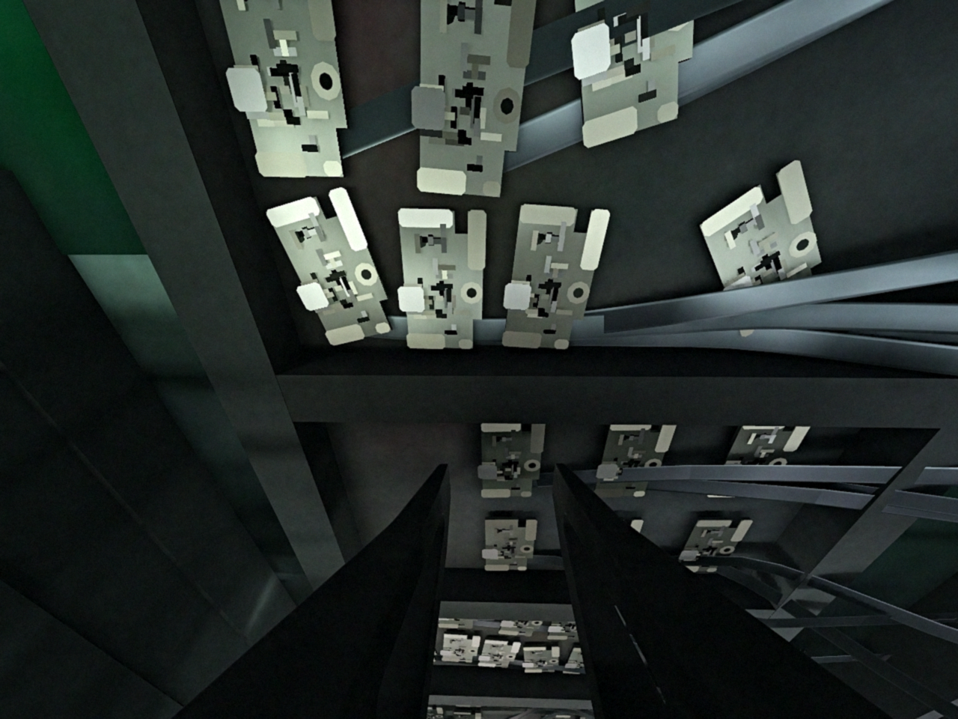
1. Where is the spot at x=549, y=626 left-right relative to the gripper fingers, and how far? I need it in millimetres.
The arm's lateral step to align the jaws with the spot at x=549, y=626 is 30 mm right.
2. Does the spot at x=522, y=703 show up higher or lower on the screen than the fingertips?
In the image, the spot at x=522, y=703 appears lower than the fingertips.
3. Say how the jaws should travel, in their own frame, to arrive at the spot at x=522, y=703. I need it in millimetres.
In the gripper frame, the offset from the fingertips to the spot at x=522, y=703 is 19 mm right, 198 mm down and 7 mm forward.
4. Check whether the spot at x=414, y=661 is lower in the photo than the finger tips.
Yes.
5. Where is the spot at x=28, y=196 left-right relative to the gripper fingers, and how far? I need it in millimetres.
The arm's lateral step to align the jaws with the spot at x=28, y=196 is 141 mm left.
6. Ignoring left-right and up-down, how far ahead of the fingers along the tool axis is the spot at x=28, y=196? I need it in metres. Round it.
The forward distance from the fingertips along the approach axis to the spot at x=28, y=196 is 0.02 m.
